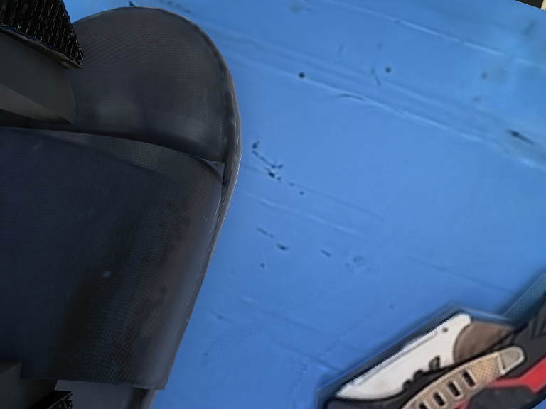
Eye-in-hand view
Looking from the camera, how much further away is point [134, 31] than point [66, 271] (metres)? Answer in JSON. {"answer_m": 0.05}
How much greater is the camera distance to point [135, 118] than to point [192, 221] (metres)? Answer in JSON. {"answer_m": 0.03}
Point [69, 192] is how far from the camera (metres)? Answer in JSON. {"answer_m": 0.16}
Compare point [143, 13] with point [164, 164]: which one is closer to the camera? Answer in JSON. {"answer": "point [164, 164]"}
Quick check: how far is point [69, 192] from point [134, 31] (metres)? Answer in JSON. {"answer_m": 0.08}
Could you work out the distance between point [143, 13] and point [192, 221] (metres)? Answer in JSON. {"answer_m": 0.09}
